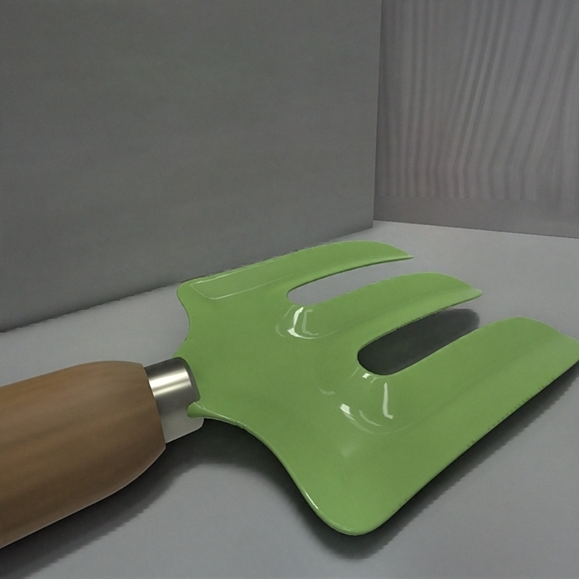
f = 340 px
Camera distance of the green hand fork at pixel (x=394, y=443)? About 5.8 centimetres.
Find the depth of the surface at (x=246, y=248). About 17.9 centimetres.
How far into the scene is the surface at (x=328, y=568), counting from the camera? About 4.5 centimetres.
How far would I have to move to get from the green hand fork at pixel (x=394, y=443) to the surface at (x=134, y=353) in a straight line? About 7.6 centimetres.
